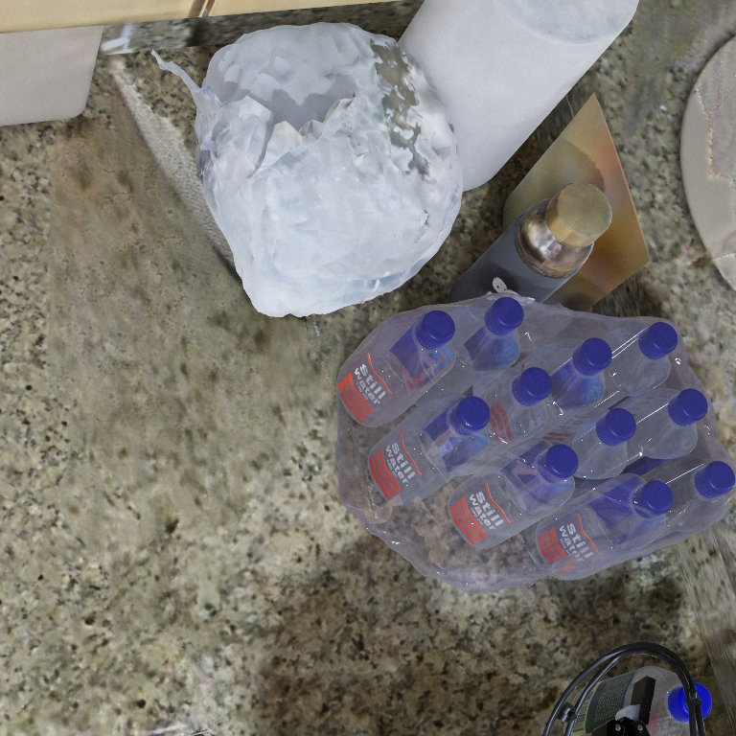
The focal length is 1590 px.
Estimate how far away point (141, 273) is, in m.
1.396
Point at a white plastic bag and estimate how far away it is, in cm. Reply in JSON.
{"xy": [333, 104], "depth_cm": 125.7}
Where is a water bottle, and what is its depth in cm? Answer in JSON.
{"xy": [367, 356], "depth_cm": 132.6}
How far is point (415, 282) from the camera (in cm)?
147.9
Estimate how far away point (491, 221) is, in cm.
152.7
